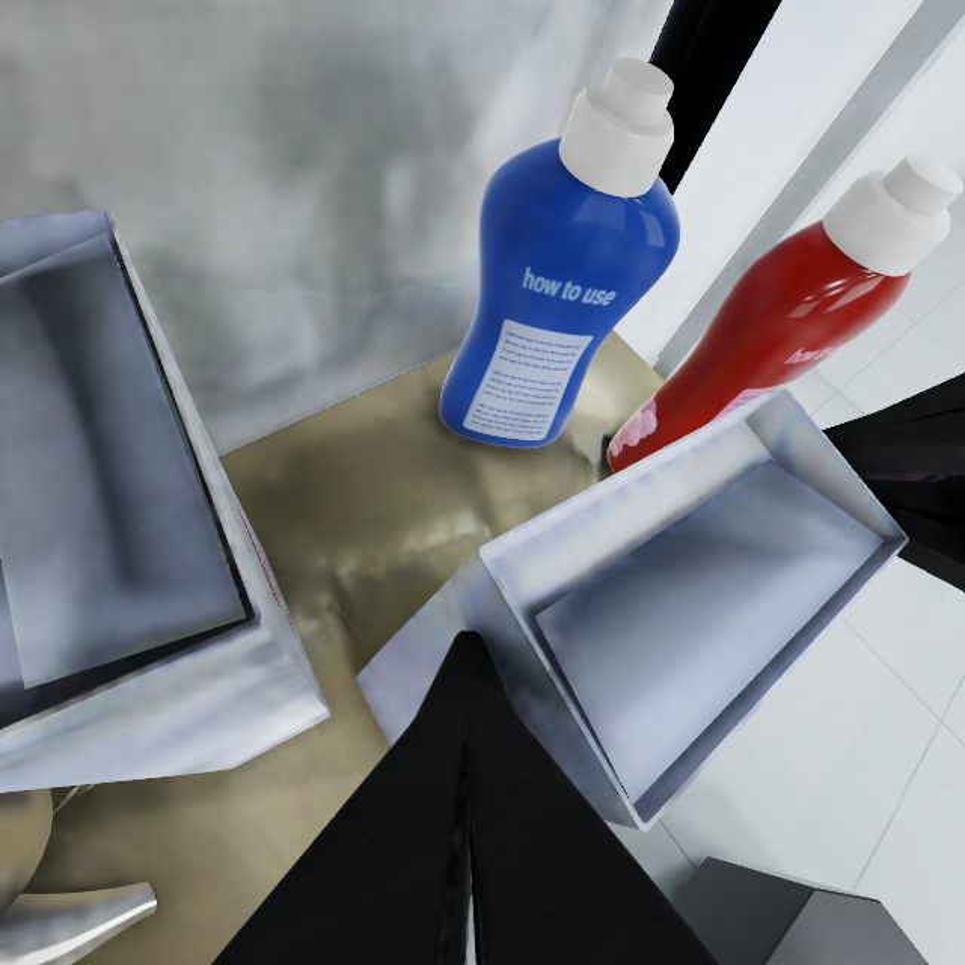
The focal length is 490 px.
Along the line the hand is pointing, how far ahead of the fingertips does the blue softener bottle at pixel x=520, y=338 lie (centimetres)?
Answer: 20.7
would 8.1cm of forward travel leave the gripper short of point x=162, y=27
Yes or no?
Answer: yes
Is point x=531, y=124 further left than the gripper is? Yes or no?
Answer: no
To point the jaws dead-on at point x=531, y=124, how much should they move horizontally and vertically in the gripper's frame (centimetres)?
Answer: right: 4.5, up: 15.2
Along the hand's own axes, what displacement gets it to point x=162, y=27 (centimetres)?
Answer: left: 11.7, up: 15.3, forward: 17.2
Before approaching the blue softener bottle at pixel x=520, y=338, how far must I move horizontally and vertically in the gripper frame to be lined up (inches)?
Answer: right: 1.2, up: 1.2
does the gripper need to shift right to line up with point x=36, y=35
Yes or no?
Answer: no
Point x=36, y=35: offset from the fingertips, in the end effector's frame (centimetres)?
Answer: left: 14.9, up: 14.4, forward: 14.7
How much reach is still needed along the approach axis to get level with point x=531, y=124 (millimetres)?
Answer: 342
